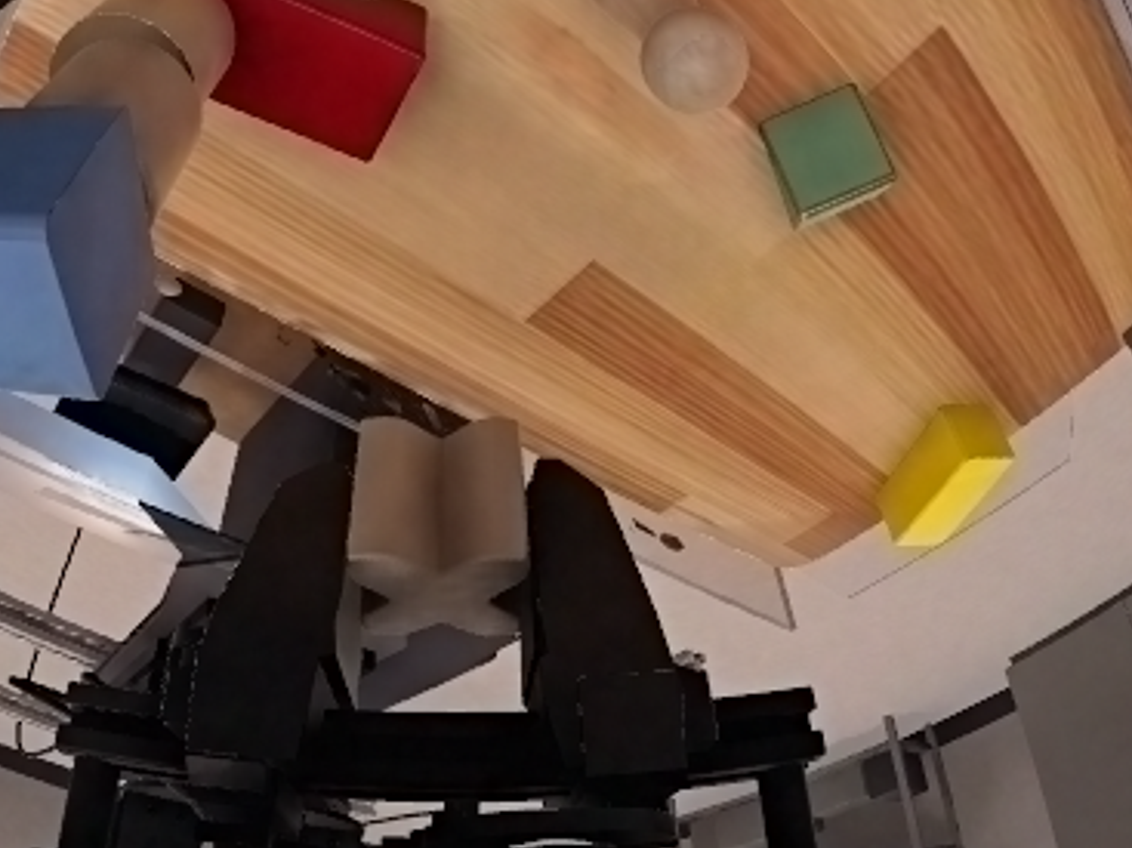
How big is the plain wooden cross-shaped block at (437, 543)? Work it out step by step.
True span ~ 2.8 cm
Endpoints: (437, 438), (437, 622)
Span in the image = 622 - 438 = 184 px
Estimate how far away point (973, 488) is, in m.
0.26
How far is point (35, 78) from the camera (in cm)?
18.5
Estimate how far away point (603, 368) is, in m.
0.26
